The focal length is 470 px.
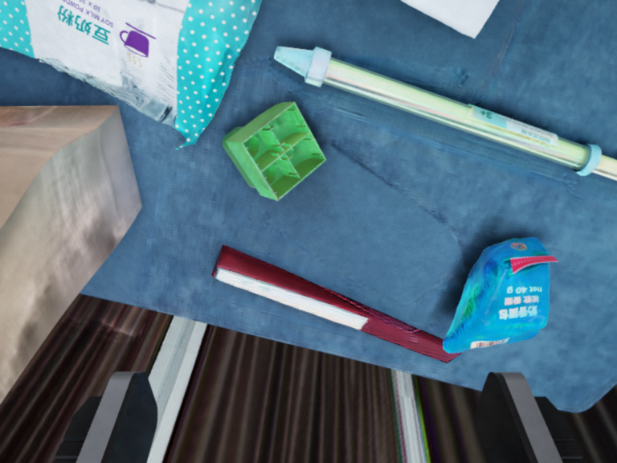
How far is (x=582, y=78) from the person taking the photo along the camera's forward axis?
1.309 feet

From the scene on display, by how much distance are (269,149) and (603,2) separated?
0.971 feet

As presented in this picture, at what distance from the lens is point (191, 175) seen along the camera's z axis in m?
0.48

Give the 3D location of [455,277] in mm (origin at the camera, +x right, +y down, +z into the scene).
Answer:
(168, 53, 533)

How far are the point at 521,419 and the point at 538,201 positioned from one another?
419mm

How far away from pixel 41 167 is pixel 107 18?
0.13 m

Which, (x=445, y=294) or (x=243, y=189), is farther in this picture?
(x=445, y=294)

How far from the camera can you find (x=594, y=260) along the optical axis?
0.51m

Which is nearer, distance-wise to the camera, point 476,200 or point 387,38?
point 387,38

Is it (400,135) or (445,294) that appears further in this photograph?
(445,294)

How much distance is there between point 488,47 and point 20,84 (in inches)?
16.58

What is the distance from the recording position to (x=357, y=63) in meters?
0.40

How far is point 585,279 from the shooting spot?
52.3 cm

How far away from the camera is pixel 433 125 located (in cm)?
43.1

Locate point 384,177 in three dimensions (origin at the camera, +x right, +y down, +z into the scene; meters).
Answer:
(0.076, -0.054, 0.465)

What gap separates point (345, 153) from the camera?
0.45 m

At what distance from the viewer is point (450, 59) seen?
0.40 meters
